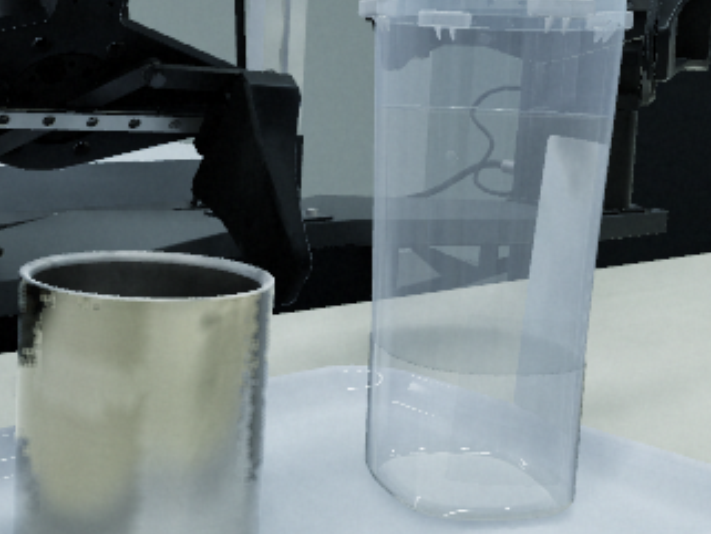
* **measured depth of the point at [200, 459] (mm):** 271
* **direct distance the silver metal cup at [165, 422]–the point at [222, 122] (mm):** 126
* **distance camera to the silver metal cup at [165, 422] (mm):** 265
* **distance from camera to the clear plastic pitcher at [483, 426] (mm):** 343
